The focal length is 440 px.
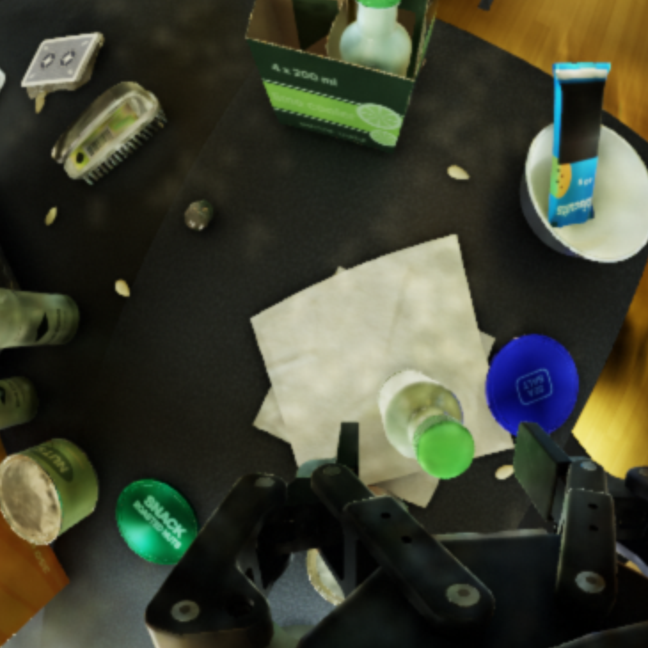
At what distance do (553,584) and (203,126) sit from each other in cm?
41.0

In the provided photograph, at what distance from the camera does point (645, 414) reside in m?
1.011

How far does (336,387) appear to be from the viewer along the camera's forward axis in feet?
1.120

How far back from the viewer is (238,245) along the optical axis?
0.360 metres

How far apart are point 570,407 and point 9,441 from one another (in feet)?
1.811

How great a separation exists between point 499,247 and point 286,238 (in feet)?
0.573

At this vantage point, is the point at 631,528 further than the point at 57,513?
No

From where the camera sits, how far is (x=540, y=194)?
33.2 cm

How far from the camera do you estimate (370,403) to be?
0.339 meters

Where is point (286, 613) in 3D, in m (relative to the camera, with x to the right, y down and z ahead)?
(-0.040, 0.267, 0.347)

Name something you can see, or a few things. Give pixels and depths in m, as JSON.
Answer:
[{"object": "bowl", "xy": [618, 173], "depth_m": 0.294}, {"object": "green lid", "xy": [155, 522], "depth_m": 0.354}, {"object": "green caddy", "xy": [320, 89], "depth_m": 0.285}]

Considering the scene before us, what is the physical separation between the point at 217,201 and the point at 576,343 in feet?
1.078

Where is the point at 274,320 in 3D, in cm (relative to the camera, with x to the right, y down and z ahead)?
(-3.9, -0.3, 34.7)

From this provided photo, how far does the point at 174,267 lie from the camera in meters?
0.365

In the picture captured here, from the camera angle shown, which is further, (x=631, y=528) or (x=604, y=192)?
(x=604, y=192)

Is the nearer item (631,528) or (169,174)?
(631,528)

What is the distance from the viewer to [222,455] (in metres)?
0.356

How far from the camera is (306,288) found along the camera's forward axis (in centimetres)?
35.4
